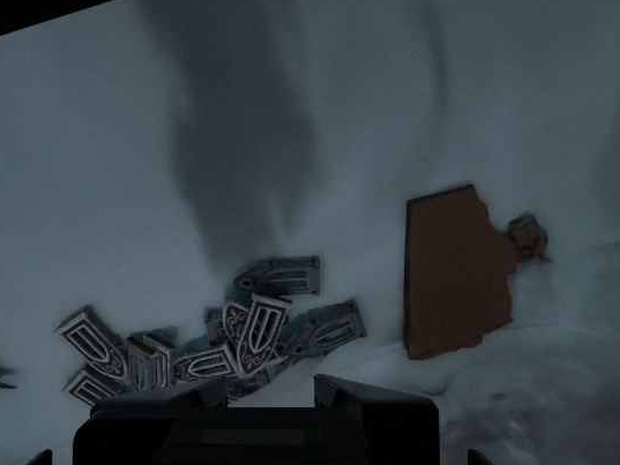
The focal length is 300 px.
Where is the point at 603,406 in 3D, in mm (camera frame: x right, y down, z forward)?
(313, 189, 360)

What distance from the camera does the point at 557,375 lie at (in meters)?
0.327

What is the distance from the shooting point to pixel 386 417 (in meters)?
0.082

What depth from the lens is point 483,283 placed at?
0.299 m

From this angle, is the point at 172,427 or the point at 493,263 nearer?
the point at 172,427

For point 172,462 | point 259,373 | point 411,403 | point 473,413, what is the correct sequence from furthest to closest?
point 473,413 > point 259,373 > point 411,403 > point 172,462

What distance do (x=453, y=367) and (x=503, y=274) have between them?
110 mm

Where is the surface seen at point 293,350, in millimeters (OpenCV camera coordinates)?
(-17, 106, 269)

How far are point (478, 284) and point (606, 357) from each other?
182 mm

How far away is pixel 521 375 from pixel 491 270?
0.368 ft

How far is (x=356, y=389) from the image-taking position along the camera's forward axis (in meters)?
0.100

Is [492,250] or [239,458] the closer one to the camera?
[239,458]

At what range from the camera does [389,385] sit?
0.321 meters

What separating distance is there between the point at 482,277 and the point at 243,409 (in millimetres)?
282

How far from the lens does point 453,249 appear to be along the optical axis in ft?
0.936

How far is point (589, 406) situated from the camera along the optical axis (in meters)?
0.350

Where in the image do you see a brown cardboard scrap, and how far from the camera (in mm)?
(439, 261), 287 mm

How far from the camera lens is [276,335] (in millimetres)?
258

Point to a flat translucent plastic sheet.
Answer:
(597, 291)
